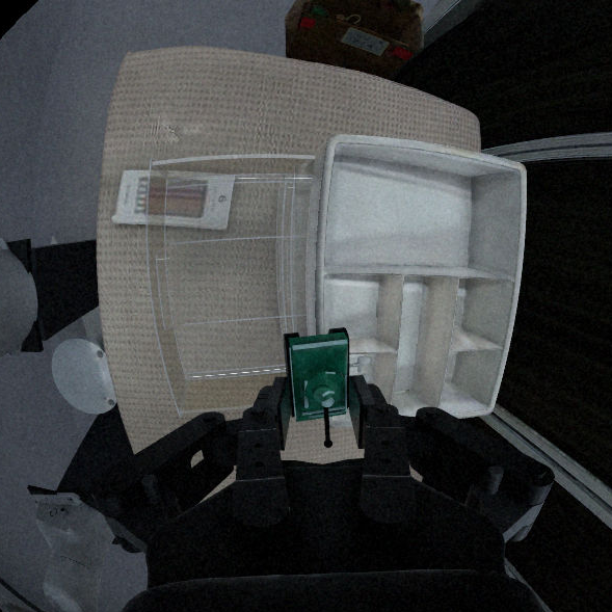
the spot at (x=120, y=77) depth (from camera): 10.8 in
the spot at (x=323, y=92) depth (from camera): 13.5 in
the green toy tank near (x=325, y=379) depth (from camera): 5.3 in
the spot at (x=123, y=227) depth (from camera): 13.2 in
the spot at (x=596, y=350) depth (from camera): 10.2 in
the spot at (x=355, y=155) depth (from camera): 7.7 in
